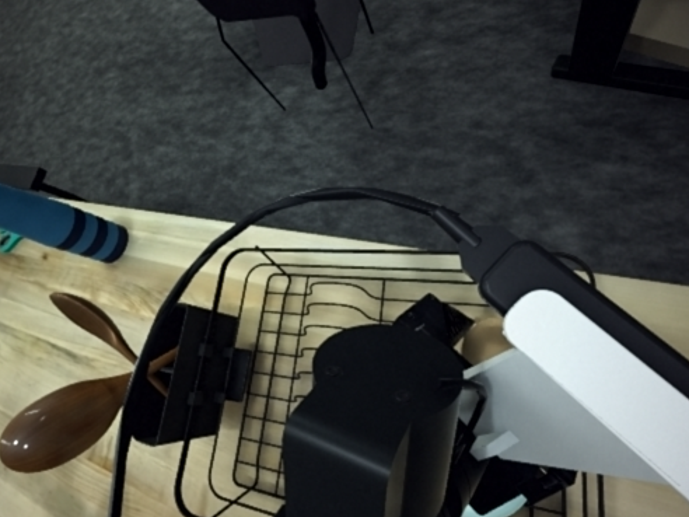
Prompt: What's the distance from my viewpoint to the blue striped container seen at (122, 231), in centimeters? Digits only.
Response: 69.7

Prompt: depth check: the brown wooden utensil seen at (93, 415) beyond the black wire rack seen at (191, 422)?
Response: No

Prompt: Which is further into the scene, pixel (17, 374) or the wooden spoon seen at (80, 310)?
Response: pixel (17, 374)

